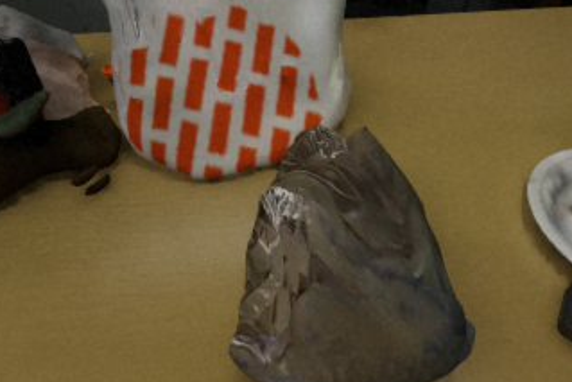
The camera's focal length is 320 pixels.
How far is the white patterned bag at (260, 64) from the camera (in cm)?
42.1
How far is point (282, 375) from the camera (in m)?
0.20
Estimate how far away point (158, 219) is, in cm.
36.6
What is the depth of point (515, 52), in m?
0.65
